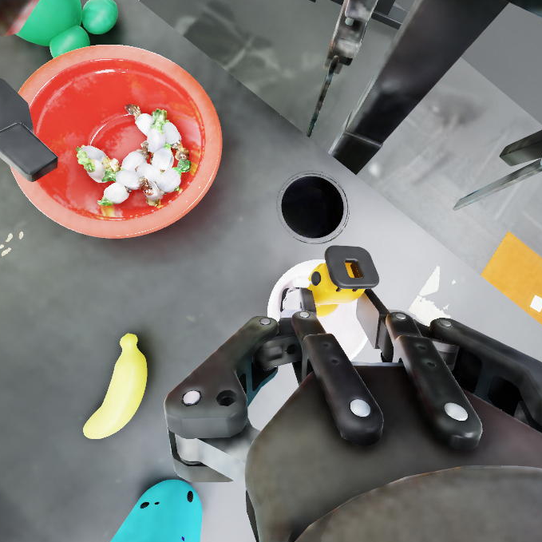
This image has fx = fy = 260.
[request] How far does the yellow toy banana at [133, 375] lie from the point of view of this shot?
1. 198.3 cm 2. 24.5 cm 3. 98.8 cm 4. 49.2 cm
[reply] 2. 24.5 cm
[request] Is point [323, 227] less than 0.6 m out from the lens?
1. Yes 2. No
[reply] 1. Yes
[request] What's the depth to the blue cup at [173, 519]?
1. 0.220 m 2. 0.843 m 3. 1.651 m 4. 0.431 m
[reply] 1. 0.220 m
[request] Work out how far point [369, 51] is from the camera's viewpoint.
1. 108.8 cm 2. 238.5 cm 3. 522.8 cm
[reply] 1. 108.8 cm
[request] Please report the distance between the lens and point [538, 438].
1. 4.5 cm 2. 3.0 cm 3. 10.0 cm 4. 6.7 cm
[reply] 4. 6.7 cm
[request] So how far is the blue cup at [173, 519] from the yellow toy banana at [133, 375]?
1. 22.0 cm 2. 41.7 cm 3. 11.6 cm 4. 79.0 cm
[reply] 3. 11.6 cm
